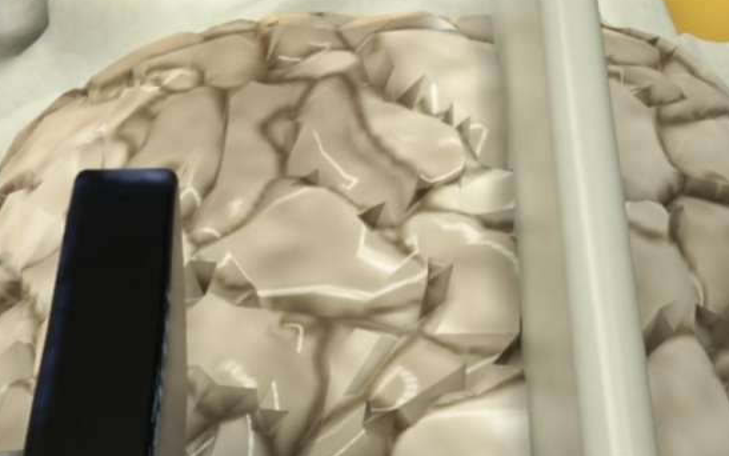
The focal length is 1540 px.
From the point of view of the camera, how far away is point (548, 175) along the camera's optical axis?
0.474 feet

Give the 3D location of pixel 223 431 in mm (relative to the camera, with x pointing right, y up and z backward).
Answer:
(-14, -20, -153)

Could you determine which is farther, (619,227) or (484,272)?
(484,272)

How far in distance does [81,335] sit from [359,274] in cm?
7.4

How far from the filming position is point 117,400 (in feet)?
0.285

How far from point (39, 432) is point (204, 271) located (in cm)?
8.0

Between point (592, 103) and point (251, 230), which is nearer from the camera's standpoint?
point (592, 103)

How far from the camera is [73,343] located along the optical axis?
91 millimetres

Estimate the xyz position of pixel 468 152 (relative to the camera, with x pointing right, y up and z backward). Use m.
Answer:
(0.012, 0.008, -0.173)

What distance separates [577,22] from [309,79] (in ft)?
0.145

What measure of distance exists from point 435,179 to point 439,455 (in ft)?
0.112

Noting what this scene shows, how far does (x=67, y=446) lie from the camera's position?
84 mm

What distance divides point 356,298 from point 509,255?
1.7cm

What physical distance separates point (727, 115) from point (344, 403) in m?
0.067

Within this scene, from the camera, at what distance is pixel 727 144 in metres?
0.184

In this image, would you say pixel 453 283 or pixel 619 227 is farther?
pixel 453 283

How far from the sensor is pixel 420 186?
0.559 feet

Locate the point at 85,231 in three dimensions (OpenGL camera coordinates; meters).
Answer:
(-0.018, 0.000, -0.100)

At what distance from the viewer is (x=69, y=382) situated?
88mm

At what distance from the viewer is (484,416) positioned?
15.3cm

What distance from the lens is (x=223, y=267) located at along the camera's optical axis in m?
0.164
